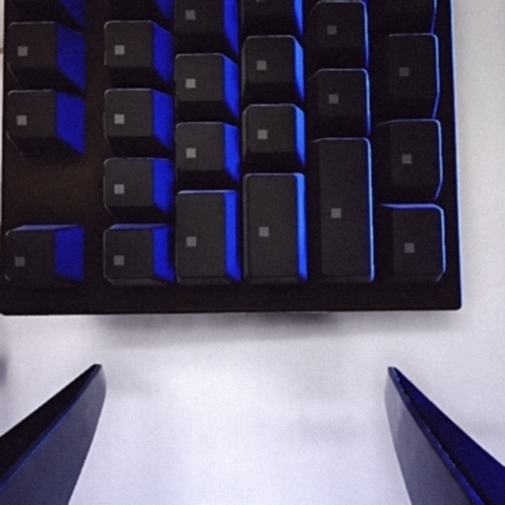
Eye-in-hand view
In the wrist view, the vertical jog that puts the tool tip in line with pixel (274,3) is 10.3 cm up.
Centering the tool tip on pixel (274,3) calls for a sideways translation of 0.8 cm to the right.
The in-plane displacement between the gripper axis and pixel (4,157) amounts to 7.0 cm to the left and 6.4 cm up.
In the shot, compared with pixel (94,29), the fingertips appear lower.
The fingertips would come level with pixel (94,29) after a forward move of 4.1 cm.
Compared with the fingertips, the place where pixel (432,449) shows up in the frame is lower.
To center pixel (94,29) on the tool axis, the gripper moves 4.5 cm to the left and 9.8 cm up.
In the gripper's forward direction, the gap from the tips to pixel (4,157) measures 2.1 cm.
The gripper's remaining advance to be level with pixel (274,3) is 3.5 cm.
